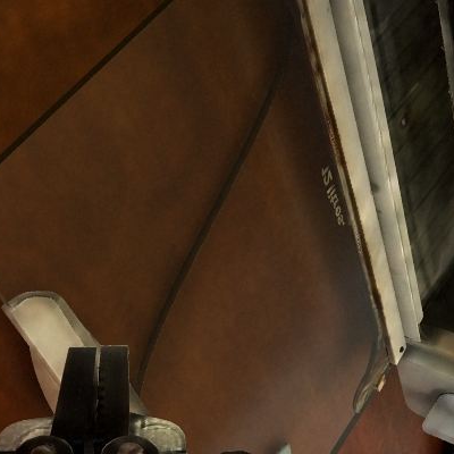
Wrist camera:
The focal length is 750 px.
Under 20 inches from my fingertips to point (420, 101)? (yes/no)

Yes.

Along the hand's own axes, what displacement gets it to point (444, 120) in inches? Round it.

right 7, up 0, forward 9

